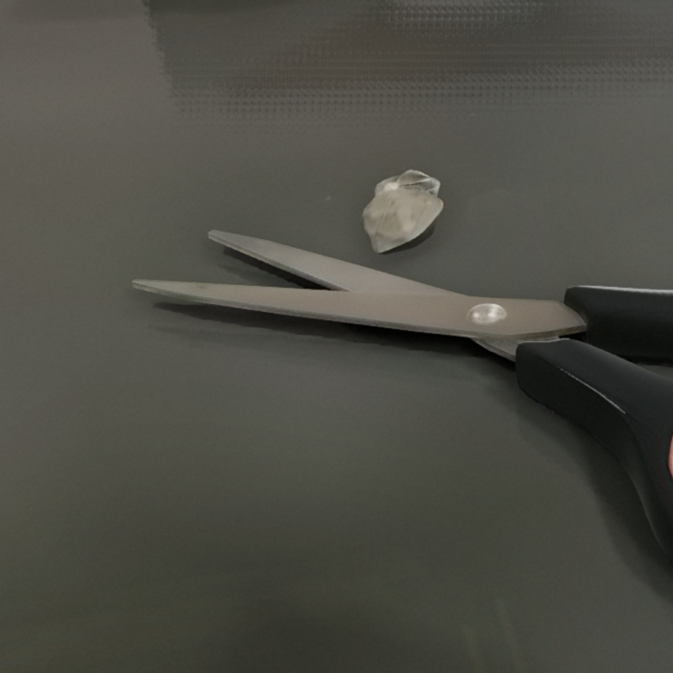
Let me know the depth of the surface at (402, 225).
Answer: roughly 32.2 cm
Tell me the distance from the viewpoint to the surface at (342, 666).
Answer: roughly 20.2 cm
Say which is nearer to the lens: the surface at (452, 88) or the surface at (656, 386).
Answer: the surface at (656, 386)
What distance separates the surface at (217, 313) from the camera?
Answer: roughly 30.8 cm
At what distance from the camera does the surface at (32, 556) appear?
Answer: roughly 23.4 cm
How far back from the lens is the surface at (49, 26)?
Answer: roughly 55.0 cm
